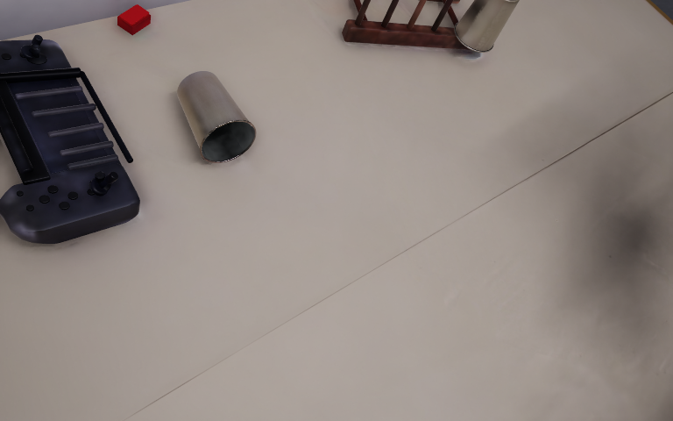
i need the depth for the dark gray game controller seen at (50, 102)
~0.577 m
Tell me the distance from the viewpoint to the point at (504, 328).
~0.633 m
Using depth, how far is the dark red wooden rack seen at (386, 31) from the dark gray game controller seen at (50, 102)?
~0.424 m
